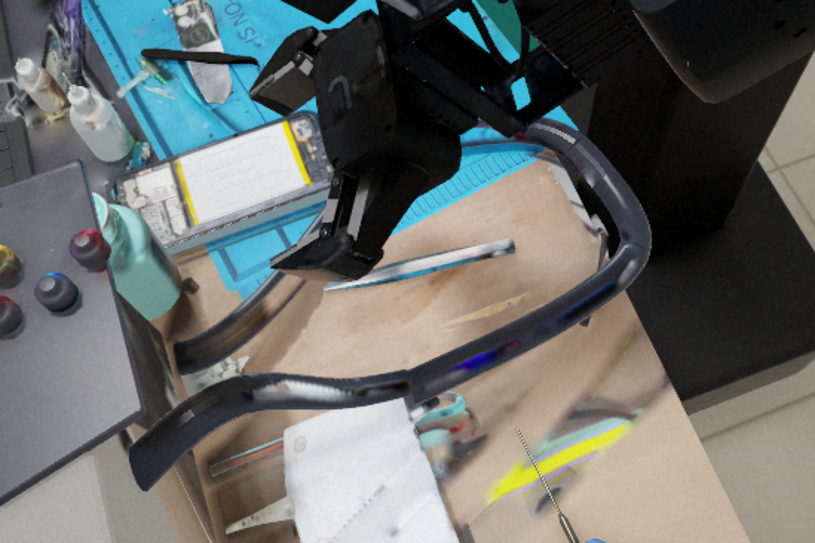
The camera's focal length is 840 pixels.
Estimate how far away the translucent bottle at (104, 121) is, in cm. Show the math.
Physical size ≈ 3.2 cm
Edge pixels: (81, 137), (117, 113)
Apparent size = sqrt((117 - 81)^2 + (137 - 113)^2) = 43 px
Distance from the camera = focal length * physical size / apparent size = 840 * 3.2 / 43 = 62.5 cm
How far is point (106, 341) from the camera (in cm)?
41.8
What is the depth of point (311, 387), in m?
0.496
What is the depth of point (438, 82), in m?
0.394
